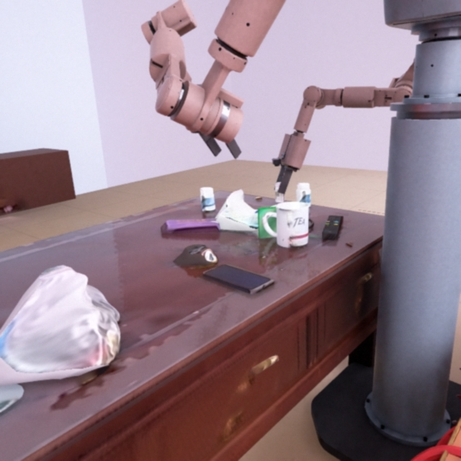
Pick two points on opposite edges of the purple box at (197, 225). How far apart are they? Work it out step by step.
True size ≈ 16.7 cm
Endpoints: (162, 225), (219, 225)
Size in pixels = 219 - 162 = 57 px
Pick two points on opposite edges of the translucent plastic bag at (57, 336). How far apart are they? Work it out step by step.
True size ≈ 16.6 cm
Endpoints: (49, 268), (63, 378)
Size in pixels = sqrt((63 - 49)^2 + (378 - 268)^2) = 111 px
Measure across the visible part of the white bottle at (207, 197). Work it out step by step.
True size ≈ 8.2 cm
Endpoints: (206, 187), (209, 211)
Size in pixels = sqrt((209 - 206)^2 + (211 - 187)^2) = 24 px
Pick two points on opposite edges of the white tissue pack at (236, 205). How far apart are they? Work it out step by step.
True size ≈ 12.0 cm
Endpoints: (236, 190), (236, 230)
Size in pixels = 230 - 190 = 40 px
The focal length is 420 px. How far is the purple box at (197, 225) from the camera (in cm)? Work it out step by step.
Depth = focal length * true size / size in pixels = 420 * 16.7 / 57 = 123.1 cm
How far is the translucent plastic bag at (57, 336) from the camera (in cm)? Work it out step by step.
Depth = focal length * true size / size in pixels = 420 * 16.6 / 111 = 62.8 cm
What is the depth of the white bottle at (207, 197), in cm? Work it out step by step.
Depth = focal length * true size / size in pixels = 420 * 8.2 / 24 = 143.5 cm
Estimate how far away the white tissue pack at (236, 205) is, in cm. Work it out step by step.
Depth = focal length * true size / size in pixels = 420 * 12.0 / 40 = 126.0 cm
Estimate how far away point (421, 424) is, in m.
1.034
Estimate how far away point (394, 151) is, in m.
0.905
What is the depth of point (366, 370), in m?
1.319
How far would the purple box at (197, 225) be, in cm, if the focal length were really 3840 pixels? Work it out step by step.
Depth = focal length * true size / size in pixels = 3840 * 16.7 / 57 = 1125.1 cm
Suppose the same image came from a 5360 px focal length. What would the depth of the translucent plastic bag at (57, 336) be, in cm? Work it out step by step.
Depth = focal length * true size / size in pixels = 5360 * 16.6 / 111 = 801.6 cm
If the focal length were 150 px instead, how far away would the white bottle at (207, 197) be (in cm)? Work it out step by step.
Depth = focal length * true size / size in pixels = 150 * 8.2 / 24 = 51.2 cm
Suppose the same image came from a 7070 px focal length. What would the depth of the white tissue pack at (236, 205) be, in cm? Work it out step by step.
Depth = focal length * true size / size in pixels = 7070 * 12.0 / 40 = 2121.0 cm
